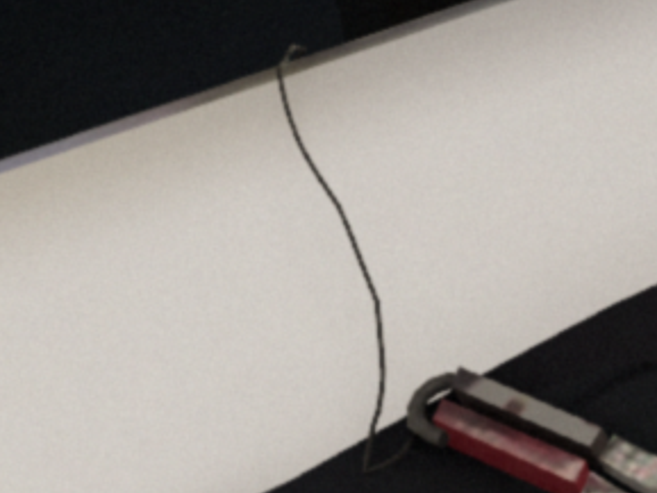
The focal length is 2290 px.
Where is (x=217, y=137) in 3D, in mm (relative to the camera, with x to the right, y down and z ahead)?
(-32, -32, 663)

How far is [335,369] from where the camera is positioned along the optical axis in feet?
1.923

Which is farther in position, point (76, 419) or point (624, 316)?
point (76, 419)

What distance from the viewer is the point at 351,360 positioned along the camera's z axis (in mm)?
587

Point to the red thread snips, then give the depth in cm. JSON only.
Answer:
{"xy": [535, 446], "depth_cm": 49.7}

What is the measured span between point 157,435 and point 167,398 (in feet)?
0.041

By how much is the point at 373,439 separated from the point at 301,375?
59 mm

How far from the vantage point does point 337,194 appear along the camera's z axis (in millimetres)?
635

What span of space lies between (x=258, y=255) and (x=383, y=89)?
73mm

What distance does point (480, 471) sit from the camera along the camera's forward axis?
512mm

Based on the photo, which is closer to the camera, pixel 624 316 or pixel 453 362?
pixel 624 316

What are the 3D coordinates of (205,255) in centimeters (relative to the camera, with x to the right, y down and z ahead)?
(-3.3, 0.2, 62.7)

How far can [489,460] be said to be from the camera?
1.669ft

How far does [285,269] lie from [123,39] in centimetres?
137.3

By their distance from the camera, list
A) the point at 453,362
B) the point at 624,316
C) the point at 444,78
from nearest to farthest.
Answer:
1. the point at 624,316
2. the point at 453,362
3. the point at 444,78

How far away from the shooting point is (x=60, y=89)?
1931 mm

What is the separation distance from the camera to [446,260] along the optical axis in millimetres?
608

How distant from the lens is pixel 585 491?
48.8 cm
